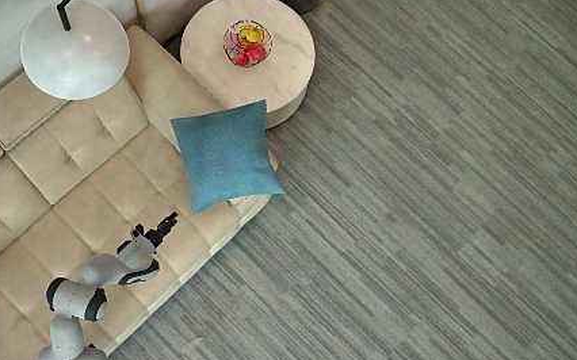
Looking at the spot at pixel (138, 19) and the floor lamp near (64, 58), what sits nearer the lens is the floor lamp near (64, 58).
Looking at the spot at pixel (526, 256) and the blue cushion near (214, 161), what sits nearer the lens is the blue cushion near (214, 161).
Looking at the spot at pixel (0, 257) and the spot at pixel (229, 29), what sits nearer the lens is the spot at pixel (0, 257).
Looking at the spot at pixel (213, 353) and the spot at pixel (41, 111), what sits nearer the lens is the spot at pixel (41, 111).
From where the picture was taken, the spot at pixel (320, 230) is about 13.0 feet away.
